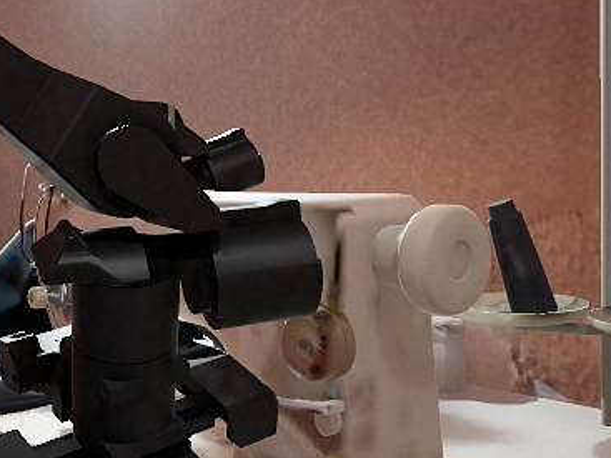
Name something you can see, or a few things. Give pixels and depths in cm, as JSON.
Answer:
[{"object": "cream sewing machine handwheel", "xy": [440, 245], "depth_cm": 61.1}, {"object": "sewing machine stitch dial", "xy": [320, 357], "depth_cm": 62.3}]

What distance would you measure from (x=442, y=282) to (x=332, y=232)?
79 millimetres

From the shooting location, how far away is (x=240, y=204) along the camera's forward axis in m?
0.72

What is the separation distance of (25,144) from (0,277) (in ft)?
2.95

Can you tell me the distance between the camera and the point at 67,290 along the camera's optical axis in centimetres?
90.5

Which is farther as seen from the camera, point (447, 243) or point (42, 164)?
point (447, 243)

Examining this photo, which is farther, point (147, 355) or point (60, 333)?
point (60, 333)

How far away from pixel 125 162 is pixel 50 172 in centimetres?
4.1

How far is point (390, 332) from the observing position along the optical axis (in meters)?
0.67

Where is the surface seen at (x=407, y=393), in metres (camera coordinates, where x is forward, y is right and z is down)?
(0.682, 0.069, 0.112)

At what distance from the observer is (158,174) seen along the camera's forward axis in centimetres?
49.1

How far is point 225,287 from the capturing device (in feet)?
1.70

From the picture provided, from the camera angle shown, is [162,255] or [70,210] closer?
[162,255]

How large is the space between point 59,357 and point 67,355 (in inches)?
0.46

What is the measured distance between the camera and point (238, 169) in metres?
1.08

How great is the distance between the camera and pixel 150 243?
527mm

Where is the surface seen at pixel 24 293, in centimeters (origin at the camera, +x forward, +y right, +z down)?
(127.7, -36.2, 8.3)

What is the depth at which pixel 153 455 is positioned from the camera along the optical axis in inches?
22.73
